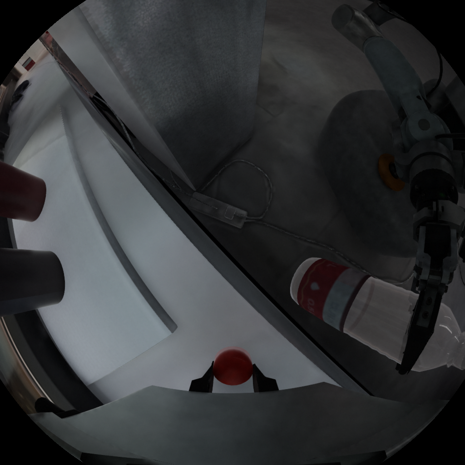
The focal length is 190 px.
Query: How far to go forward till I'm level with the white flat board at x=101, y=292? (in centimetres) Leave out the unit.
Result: 2.0
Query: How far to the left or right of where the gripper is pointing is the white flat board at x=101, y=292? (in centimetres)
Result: 13.6 left
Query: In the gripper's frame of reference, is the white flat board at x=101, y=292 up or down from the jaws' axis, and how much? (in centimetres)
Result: 5.1 up
